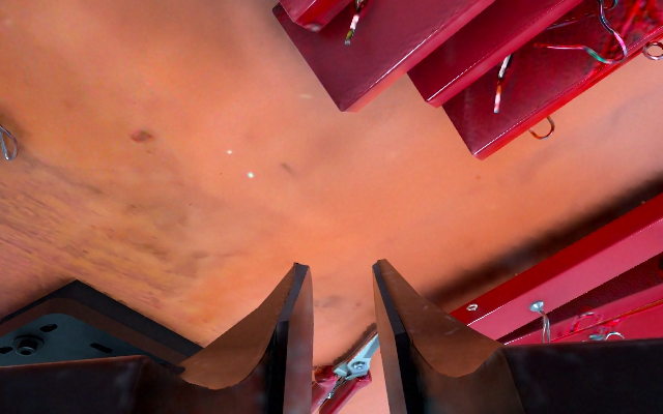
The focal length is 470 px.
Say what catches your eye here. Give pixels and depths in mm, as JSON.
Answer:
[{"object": "red bar", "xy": [503, 315], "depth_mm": 315}, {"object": "red handled snips", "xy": [356, 368], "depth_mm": 392}]

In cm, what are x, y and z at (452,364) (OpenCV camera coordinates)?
(1.7, 2.2, 6.7)

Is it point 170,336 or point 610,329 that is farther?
point 610,329

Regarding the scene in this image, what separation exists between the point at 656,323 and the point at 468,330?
37.8 centimetres

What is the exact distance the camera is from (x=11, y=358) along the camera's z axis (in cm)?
27.8

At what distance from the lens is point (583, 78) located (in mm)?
171

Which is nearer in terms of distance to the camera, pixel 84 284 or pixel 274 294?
pixel 274 294

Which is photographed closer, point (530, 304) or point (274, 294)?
point (274, 294)

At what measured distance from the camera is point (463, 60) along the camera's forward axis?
163mm

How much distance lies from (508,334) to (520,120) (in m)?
0.22

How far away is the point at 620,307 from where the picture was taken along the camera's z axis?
32.8 centimetres

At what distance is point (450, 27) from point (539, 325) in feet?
0.89

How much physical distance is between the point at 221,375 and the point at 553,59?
16.7 centimetres

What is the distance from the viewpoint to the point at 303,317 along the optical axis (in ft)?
0.39

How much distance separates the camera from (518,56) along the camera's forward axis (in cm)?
18.3

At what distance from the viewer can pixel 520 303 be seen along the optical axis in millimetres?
309

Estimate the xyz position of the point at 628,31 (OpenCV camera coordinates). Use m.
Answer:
(0.105, -0.062, 0.165)

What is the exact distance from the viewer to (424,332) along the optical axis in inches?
3.39
